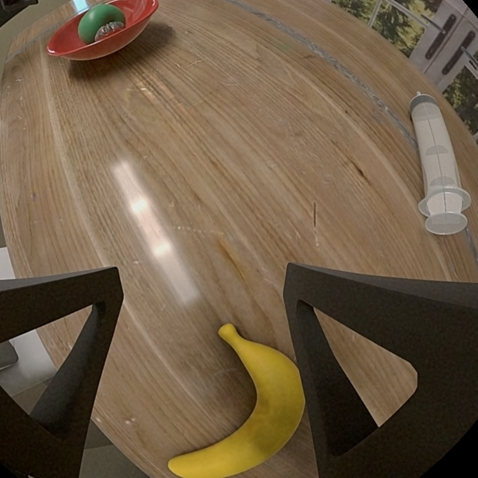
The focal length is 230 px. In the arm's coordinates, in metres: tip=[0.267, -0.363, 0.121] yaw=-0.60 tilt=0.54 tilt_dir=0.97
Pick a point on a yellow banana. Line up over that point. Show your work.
Yellow banana: pixel (279, 396)
Going straight down, the gripper lands at: (209, 279)
Offset right in the image ≈ 0.047 m
Offset up in the image ≈ -0.081 m
Image right, in the arm's axes = (cos(yaw), sin(yaw)) = (cos(-0.60), sin(-0.60)) = (0.825, -0.565)
Image up, in the arm's axes = (-sin(yaw), cos(yaw)) = (0.565, 0.825)
Move = offset right × image right + offset up × image up = 0.047 × (0.825, -0.565) + (-0.081) × (0.565, 0.825) = (-0.007, -0.093) m
Goal = tip + move = (0.267, -0.363) + (-0.007, -0.093) = (0.260, -0.456) m
Length of the move = √((-0.007)² + (-0.093)²) = 0.093 m
Already lined up (within 0.02 m)? 0.093 ≥ 0.02, so no
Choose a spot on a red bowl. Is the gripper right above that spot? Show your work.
Red bowl: pixel (70, 40)
Going straight down, the gripper lands at: (209, 279)
Offset right in the image ≈ -0.214 m
Offset up in the image ≈ 0.311 m
Image right, in the arm's axes = (cos(yaw), sin(yaw)) = (cos(-0.60), sin(-0.60)) = (0.825, -0.565)
Image up, in the arm's axes = (-sin(yaw), cos(yaw)) = (0.565, 0.825)
Move = offset right × image right + offset up × image up = -0.214 × (0.825, -0.565) + 0.311 × (0.565, 0.825) = (-0.001, 0.377) m
Goal = tip + move = (0.267, -0.363) + (-0.001, 0.377) = (0.266, 0.014) m
Length of the move = √((-0.001)² + 0.377²) = 0.377 m
Lined up (within 0.02 m)? 0.377 ≥ 0.02, so no
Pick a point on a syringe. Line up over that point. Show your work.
Syringe: pixel (426, 113)
Going straight down, the gripper lands at: (209, 279)
Offset right in the image ≈ 0.261 m
Offset up in the image ≈ 0.171 m
Image right, in the arm's axes = (cos(yaw), sin(yaw)) = (cos(-0.60), sin(-0.60)) = (0.825, -0.565)
Image up, in the arm's axes = (-sin(yaw), cos(yaw)) = (0.565, 0.825)
Move = offset right × image right + offset up × image up = 0.261 × (0.825, -0.565) + 0.171 × (0.565, 0.825) = (0.312, -0.006) m
Goal = tip + move = (0.267, -0.363) + (0.312, -0.006) = (0.579, -0.369) m
Length of the move = √(0.312² + (-0.006)²) = 0.312 m
Already lined up (within 0.02 m)? 0.312 ≥ 0.02, so no
